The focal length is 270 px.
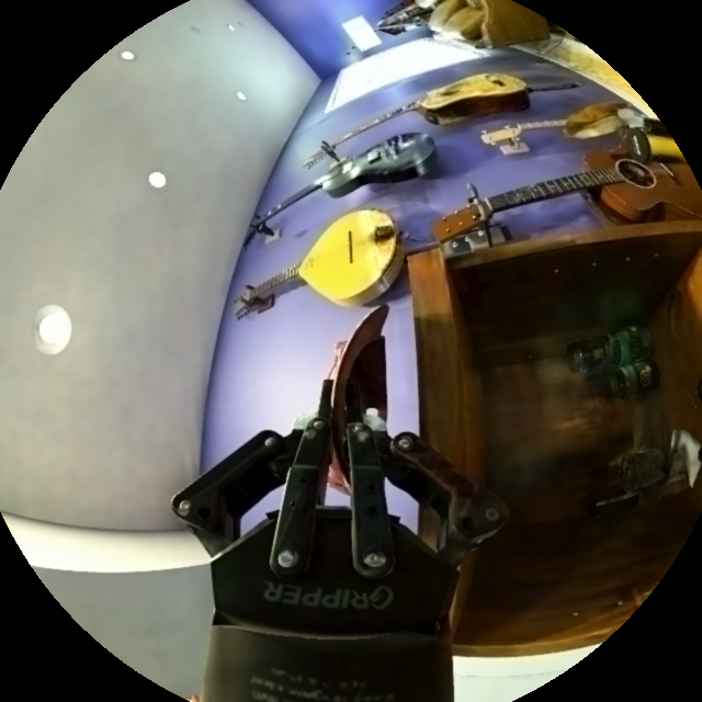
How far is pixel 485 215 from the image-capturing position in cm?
50.0

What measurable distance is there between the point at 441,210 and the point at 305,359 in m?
0.654

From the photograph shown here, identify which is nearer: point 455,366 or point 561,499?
point 455,366

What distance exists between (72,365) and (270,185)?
1608 mm

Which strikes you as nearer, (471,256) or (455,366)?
(455,366)

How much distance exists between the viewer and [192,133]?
1026mm

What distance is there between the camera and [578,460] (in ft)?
1.169

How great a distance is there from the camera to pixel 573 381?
41.1 centimetres

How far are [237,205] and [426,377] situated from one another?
167.0 centimetres

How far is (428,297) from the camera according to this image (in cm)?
21.0

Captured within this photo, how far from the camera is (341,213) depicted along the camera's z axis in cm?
99.2

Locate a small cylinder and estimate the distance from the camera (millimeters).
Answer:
(593, 352), 291 millimeters

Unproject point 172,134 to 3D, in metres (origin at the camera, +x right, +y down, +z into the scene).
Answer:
(-1.015, -1.234, 0.906)

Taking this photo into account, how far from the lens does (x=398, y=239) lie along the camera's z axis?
0.682 meters

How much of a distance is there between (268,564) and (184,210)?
1.498 metres

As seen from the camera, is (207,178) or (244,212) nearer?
(207,178)

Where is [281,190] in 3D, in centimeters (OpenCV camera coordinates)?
(-43.4, -100.1, 141.0)

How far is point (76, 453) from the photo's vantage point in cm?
50.7

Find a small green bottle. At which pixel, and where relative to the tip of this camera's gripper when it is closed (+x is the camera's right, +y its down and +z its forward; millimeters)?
(634, 343), offset (456, -35, 93)
